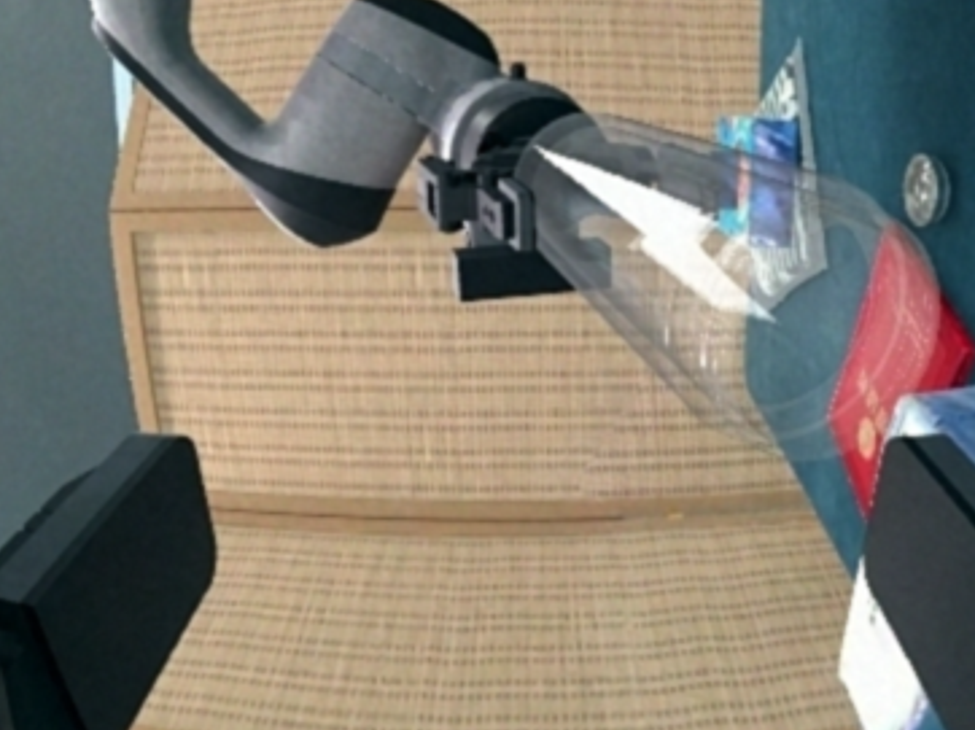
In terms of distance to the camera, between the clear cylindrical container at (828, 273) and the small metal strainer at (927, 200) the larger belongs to the small metal strainer.
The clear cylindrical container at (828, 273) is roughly 6.1 centimeters across.
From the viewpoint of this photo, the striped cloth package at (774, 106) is 85.9 centimeters away.
